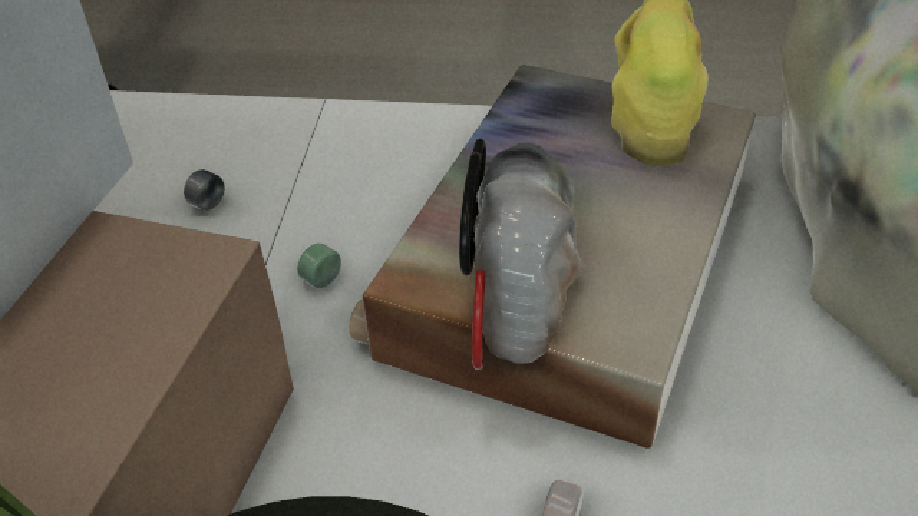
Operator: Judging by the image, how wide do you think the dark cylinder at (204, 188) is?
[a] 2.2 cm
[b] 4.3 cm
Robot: a
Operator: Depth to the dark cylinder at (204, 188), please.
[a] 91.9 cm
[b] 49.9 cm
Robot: b
